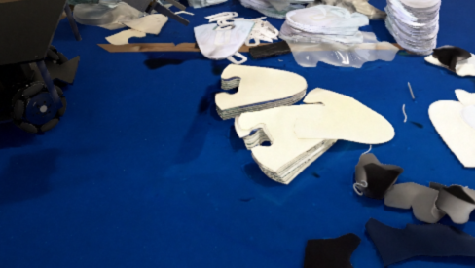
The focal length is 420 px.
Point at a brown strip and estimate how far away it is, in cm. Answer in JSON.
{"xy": [161, 46], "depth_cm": 189.3}
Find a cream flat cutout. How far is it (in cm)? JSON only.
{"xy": [460, 134], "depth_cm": 134.5}
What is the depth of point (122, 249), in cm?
104.9
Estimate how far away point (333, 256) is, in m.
1.006
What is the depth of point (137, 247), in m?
1.054
